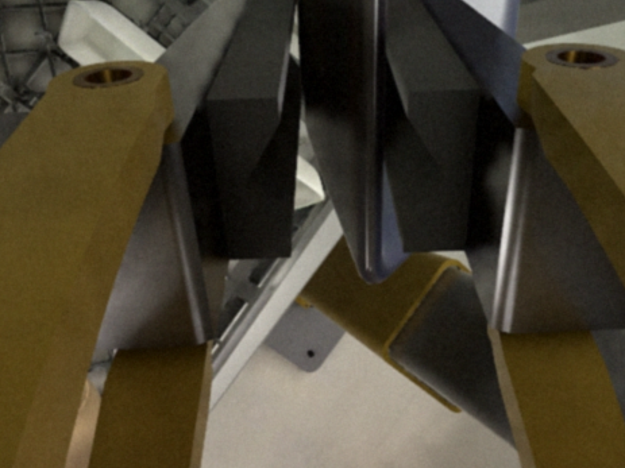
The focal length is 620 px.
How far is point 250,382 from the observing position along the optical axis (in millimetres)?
1526

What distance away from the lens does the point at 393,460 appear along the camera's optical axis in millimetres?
1680

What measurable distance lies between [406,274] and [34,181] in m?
0.829

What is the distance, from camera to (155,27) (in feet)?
1.945

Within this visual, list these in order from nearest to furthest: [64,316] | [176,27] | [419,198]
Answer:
[64,316] → [419,198] → [176,27]

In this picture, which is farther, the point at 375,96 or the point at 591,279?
the point at 375,96

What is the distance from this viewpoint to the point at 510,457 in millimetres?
1802

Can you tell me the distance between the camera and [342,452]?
1.629 meters

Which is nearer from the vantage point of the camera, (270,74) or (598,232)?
(598,232)

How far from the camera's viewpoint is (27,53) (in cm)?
55.3

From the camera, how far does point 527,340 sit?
6.3cm

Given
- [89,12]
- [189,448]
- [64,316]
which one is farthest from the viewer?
[89,12]

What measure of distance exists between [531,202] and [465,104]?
0.050ft

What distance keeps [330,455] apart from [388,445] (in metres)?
0.165

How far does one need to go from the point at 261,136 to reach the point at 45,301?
0.043 m

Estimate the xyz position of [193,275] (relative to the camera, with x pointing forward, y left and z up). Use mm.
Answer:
(60, 11, -4)

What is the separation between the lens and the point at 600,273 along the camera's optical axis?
0.059 m

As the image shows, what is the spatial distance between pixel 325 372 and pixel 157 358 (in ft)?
5.117

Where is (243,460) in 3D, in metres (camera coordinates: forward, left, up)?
(1.547, 0.170, -0.561)

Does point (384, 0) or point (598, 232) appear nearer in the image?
point (598, 232)

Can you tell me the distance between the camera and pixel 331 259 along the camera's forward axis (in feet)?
3.593

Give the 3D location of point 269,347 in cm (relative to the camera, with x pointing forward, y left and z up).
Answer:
(153.0, 10.5, -27.7)

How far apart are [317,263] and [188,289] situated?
23.51 inches
